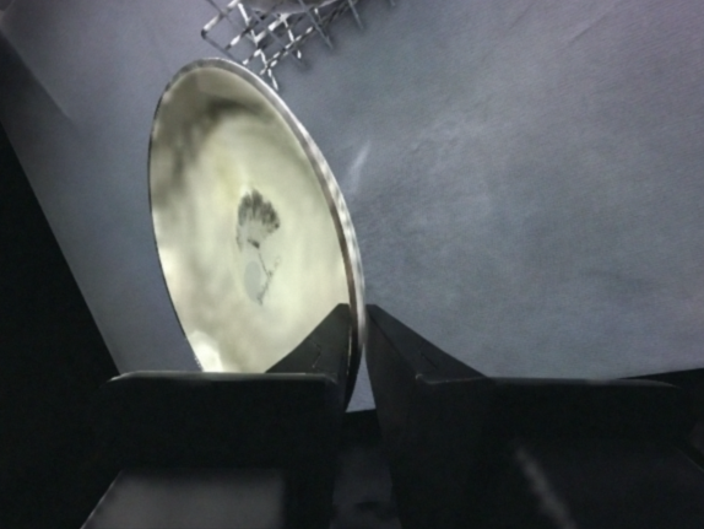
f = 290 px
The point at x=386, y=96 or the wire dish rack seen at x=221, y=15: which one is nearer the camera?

the wire dish rack seen at x=221, y=15

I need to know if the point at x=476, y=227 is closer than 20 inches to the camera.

yes

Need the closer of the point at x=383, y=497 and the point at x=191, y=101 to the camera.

the point at x=191, y=101

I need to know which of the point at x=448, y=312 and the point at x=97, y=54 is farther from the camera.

the point at x=97, y=54

